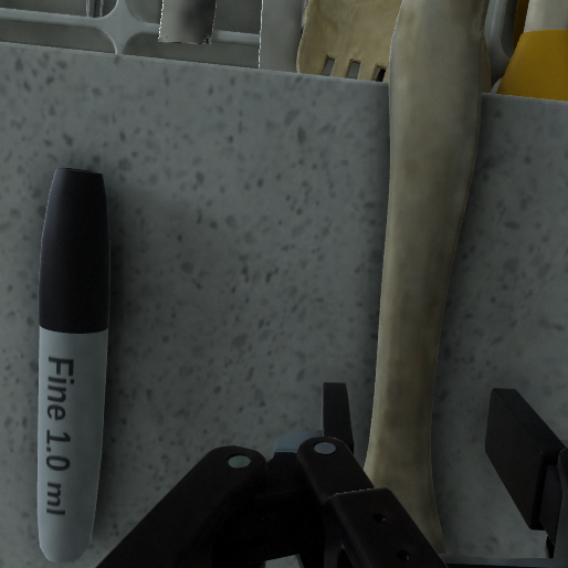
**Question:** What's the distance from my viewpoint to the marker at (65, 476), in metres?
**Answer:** The marker at (65, 476) lies at roughly 0.186 m from the camera.

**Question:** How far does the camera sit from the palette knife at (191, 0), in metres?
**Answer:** Seen from the camera, the palette knife at (191, 0) lies at a depth of 0.275 m.

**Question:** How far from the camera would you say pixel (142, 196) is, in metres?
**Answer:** Pixel (142, 196) appears at a camera distance of 0.184 m.

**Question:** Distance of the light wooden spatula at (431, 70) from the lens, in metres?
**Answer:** In camera coordinates, the light wooden spatula at (431, 70) has a depth of 0.162 m.

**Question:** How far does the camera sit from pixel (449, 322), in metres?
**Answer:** Pixel (449, 322) lies at roughly 0.186 m from the camera.

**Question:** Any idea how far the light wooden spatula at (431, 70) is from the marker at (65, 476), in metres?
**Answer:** Straight-line distance, the light wooden spatula at (431, 70) to the marker at (65, 476): 0.178 m.

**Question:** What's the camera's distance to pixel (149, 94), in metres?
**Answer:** Relative to the camera, pixel (149, 94) sits at a depth of 0.177 m.

